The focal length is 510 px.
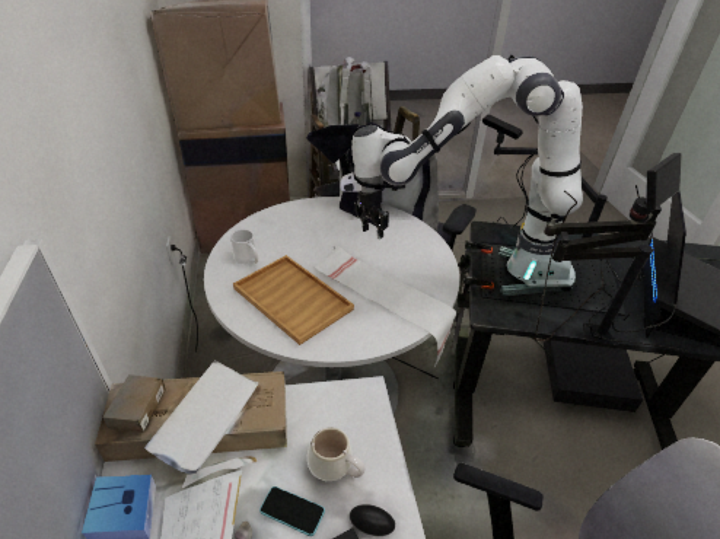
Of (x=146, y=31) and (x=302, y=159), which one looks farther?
(x=302, y=159)

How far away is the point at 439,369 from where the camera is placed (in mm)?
2446

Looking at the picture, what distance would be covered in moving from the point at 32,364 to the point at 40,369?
0.029 meters

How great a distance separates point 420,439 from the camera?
2149 millimetres

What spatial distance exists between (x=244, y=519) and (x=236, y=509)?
3.1cm

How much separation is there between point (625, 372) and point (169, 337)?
205.9 cm

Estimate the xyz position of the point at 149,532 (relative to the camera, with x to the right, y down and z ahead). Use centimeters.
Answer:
(-46.8, 58.5, 110.4)

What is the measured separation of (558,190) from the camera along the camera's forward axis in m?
1.474

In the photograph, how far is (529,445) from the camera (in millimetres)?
2148

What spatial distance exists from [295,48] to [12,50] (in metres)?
1.912

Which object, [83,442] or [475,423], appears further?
[475,423]

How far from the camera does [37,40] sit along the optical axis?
1.200 meters

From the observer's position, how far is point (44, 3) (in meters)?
1.259

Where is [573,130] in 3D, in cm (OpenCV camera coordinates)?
(57.8, -37.4, 142.1)

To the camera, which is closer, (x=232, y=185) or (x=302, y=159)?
(x=232, y=185)

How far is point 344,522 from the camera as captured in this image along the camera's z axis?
1.148m

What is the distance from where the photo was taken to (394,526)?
3.707 feet
